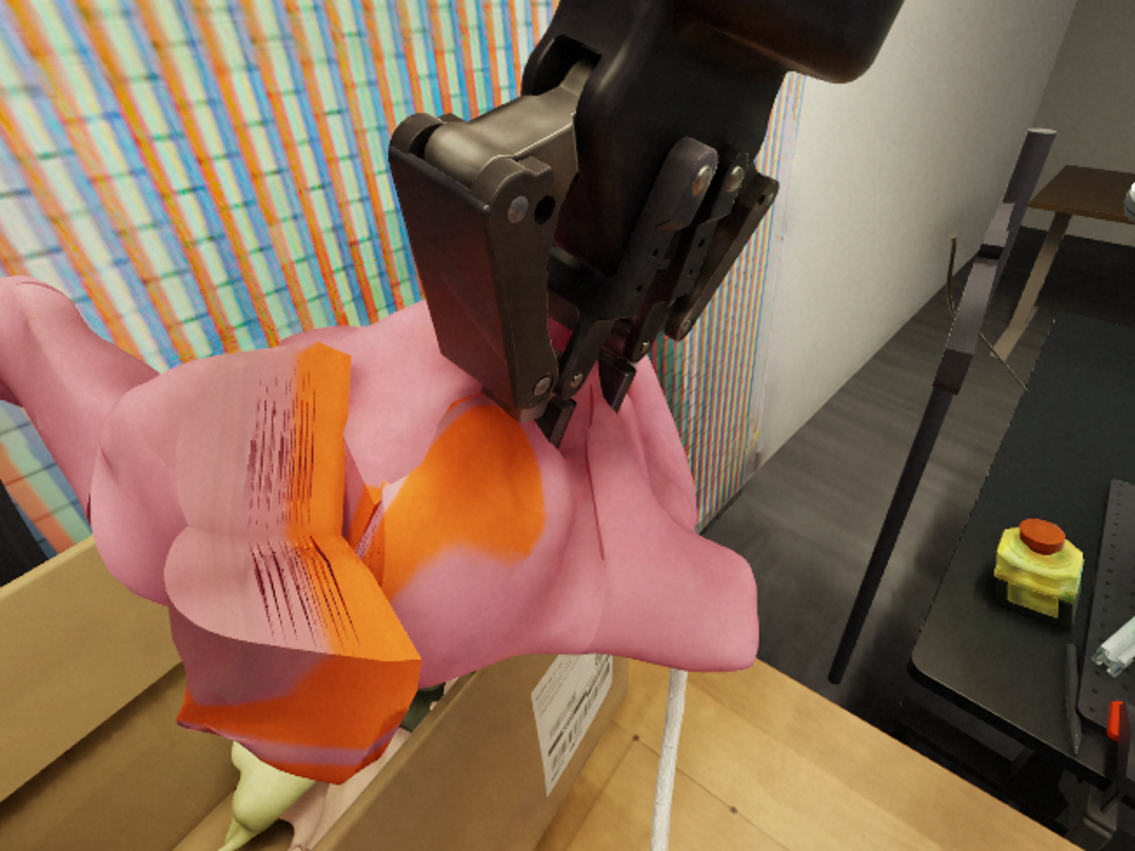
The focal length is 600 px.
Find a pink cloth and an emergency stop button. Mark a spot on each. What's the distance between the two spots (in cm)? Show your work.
Pink cloth: pixel (319, 575), depth ≈ 10.9 cm
Emergency stop button: pixel (1048, 566), depth ≈ 70.7 cm
Difference across the image ≈ 59.8 cm
Depth difference = 70.7 - 10.9 = 59.8 cm
Distance = √(difference across the image² + depth difference²) = √(59.8² + 59.8²) = 84.6 cm
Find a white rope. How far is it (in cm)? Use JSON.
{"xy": [662, 850], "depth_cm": 42.2}
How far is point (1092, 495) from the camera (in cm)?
91.2
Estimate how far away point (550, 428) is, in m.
0.162
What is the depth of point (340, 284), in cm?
68.0
